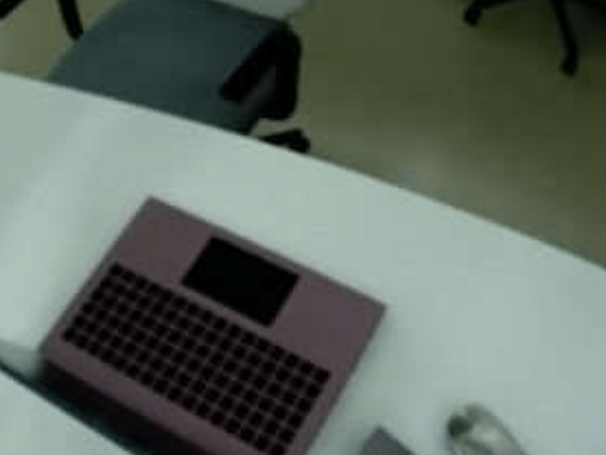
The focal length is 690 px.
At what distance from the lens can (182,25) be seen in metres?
1.42

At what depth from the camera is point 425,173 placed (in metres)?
1.81

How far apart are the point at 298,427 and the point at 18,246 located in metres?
0.42

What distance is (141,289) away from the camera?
757 mm

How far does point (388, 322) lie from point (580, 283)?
251 mm

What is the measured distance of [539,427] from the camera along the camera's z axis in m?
0.70

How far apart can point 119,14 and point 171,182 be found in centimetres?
75.9

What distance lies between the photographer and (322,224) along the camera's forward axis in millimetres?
831

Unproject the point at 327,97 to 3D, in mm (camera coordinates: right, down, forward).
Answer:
(75, -370, 1953)

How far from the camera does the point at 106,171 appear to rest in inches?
34.33

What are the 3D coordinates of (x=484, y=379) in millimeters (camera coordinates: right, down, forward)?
(203, 159, 729)

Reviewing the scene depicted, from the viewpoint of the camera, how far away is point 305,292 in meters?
0.76

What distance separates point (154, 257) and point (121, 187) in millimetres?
130

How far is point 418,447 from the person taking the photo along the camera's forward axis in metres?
0.69

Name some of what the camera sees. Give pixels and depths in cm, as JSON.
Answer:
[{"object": "maroon laptop", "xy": [219, 405], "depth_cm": 68.6}]
